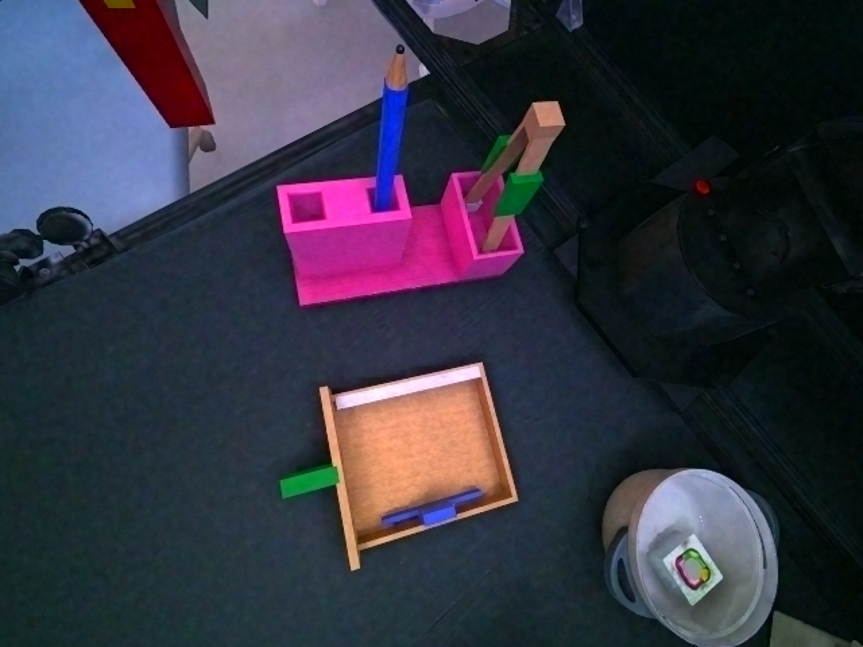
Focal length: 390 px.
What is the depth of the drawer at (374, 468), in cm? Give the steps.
True size ≈ 16.8 cm
Edge pixels: (281, 493), (501, 435)
Apparent size = sqrt((501 - 281)^2 + (493 - 435)^2) = 228 px
Depth = focal length * true size / apparent size = 390 * 16.8 / 228 = 28.7 cm
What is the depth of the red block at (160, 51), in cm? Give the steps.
True size ≈ 1.9 cm
Edge pixels: (130, 73), (183, 35)
Apparent size = sqrt((183 - 130)^2 + (73 - 35)^2) = 65 px
Depth = focal length * true size / apparent size = 390 * 1.9 / 65 = 11.4 cm
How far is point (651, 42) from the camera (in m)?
0.411
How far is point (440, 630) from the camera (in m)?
0.295
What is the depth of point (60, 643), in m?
0.255
